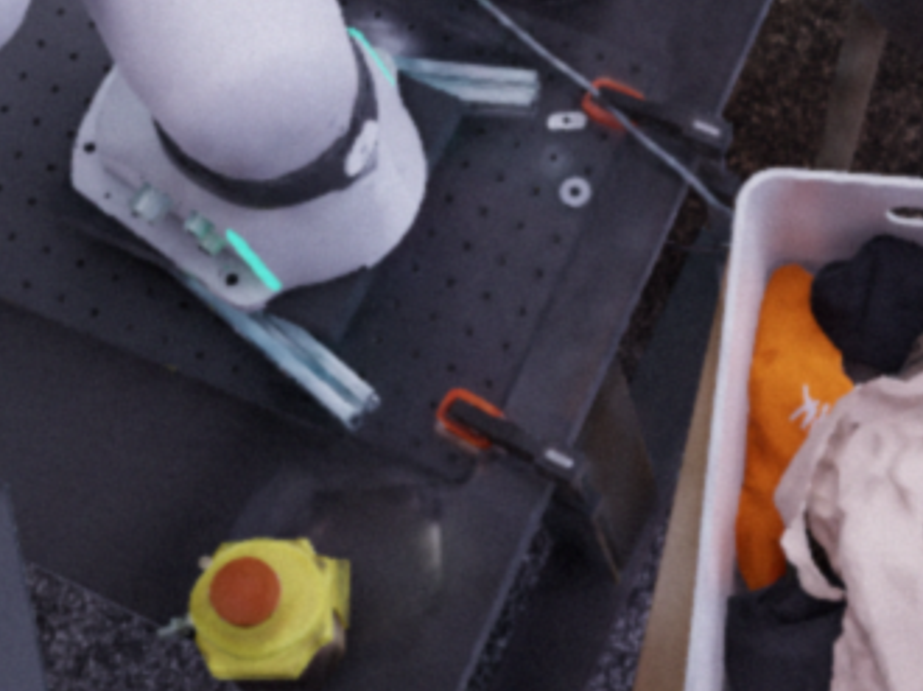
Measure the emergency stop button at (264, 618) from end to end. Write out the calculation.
True size ≈ 8.8 cm
Edges: (228, 679), (310, 544)
Size in pixels = √((310 − 228)² + (679 − 544)²) = 158 px
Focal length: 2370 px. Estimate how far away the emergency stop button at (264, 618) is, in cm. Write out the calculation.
Distance from the camera = focal length × true size / size in pixels = 2370 × 8.8 / 158 = 132.0 cm
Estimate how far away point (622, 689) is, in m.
2.190
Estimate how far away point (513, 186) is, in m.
1.522
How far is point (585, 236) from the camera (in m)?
1.517
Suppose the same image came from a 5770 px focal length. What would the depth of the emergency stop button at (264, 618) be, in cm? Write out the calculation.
Distance from the camera = focal length × true size / size in pixels = 5770 × 8.8 / 158 = 321.4 cm
